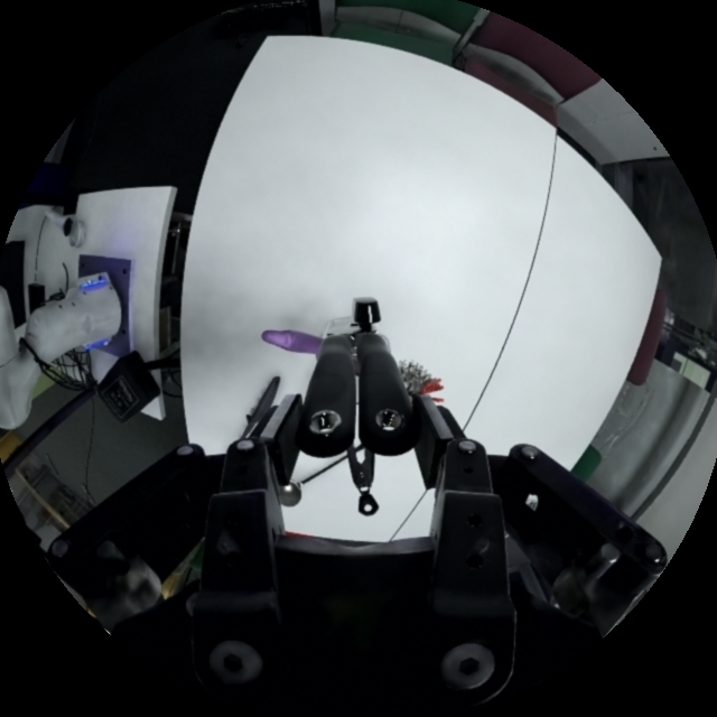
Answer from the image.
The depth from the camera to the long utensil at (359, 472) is 0.299 m.
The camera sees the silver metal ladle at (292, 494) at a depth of 0.671 m.
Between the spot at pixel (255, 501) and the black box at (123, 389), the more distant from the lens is the black box at (123, 389).
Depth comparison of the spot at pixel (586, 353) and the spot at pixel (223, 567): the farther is the spot at pixel (586, 353).
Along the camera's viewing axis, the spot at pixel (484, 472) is 0.054 m out.
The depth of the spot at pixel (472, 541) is 0.032 m.
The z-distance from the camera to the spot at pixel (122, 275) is 0.397 m.
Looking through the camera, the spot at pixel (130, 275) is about 0.401 m away.
